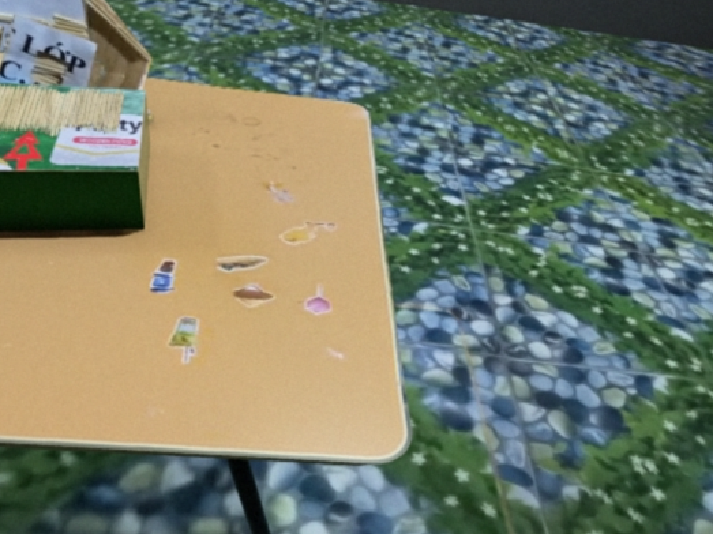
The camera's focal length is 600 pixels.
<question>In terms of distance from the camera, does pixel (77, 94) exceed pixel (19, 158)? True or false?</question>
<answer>True</answer>
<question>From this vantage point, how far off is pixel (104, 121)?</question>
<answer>~15.9 in</answer>
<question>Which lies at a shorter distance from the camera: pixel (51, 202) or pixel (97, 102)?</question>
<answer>Pixel (51, 202)</answer>
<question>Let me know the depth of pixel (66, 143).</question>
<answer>~14.8 in</answer>
